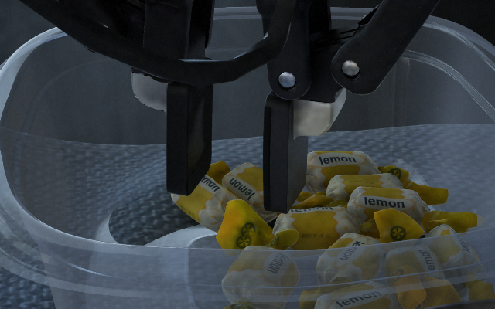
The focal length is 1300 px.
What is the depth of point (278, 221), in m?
0.417
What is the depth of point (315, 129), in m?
0.367
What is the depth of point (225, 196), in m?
0.426
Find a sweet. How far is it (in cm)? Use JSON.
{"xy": [388, 221], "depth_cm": 40.4}
